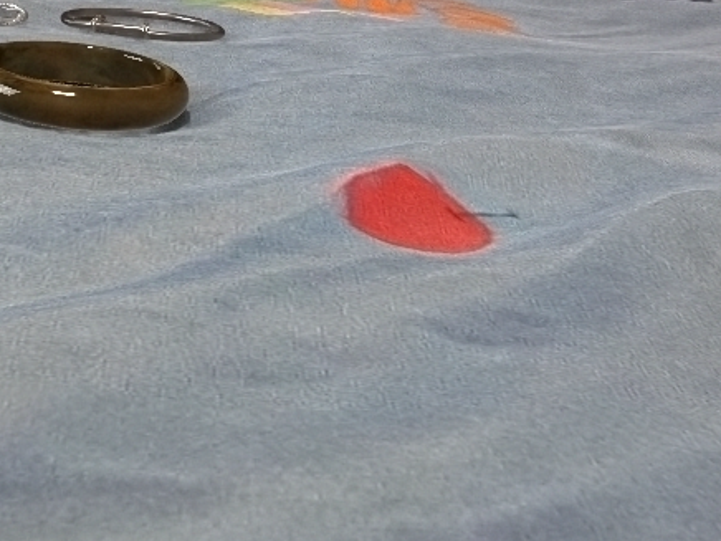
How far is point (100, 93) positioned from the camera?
549mm

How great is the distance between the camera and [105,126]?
552mm

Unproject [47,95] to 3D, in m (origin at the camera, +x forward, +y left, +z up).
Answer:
(0.545, 0.101, 0.056)

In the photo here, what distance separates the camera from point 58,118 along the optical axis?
0.547 m

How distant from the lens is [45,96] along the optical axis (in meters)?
0.545

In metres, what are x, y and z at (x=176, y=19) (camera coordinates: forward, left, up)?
(0.758, 0.083, 0.112)

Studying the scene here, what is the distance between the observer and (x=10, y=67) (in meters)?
0.596

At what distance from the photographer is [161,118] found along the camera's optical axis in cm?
56.4

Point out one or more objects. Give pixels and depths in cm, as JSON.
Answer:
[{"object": "glossy brown bangle", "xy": [134, 83], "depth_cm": 60.7}, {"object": "thin silver bangle", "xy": [106, 28], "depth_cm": 69.4}]

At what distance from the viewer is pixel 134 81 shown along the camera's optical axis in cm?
60.7

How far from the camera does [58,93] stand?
54.6cm
